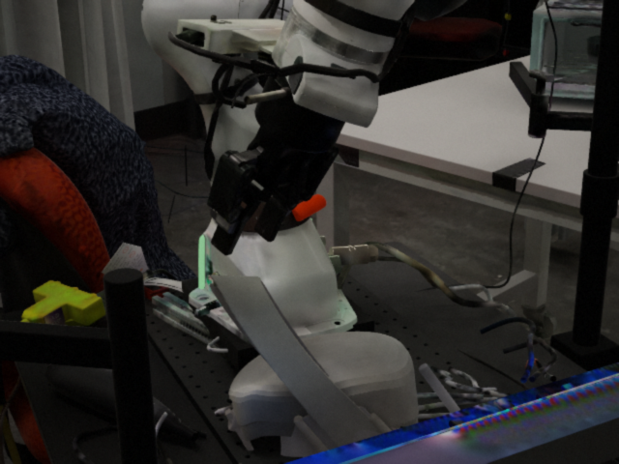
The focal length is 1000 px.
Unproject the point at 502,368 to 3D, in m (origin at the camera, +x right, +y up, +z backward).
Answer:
(0.225, -0.160, -1.173)

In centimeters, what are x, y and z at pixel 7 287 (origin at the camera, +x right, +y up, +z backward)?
(-46.9, -8.6, -155.8)

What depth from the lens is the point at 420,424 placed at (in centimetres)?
89.5

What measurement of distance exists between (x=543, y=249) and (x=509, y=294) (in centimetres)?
16.9

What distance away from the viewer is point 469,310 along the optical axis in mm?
1318

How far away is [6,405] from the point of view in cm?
122.8

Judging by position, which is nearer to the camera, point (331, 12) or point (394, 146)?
point (331, 12)

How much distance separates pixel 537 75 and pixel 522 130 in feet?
2.133

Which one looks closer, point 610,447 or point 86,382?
point 610,447

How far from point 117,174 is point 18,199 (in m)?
0.250

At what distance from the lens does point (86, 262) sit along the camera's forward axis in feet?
4.456

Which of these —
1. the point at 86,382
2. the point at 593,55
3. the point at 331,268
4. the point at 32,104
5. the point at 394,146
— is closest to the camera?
the point at 86,382

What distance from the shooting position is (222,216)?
0.845 m

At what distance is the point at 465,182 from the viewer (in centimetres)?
181.1

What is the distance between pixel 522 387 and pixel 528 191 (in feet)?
2.090

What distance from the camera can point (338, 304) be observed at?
46.66 inches

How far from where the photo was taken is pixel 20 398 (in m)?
1.653

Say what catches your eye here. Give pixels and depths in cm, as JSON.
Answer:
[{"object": "white vr headset", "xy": [291, 390], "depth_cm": 94.7}]
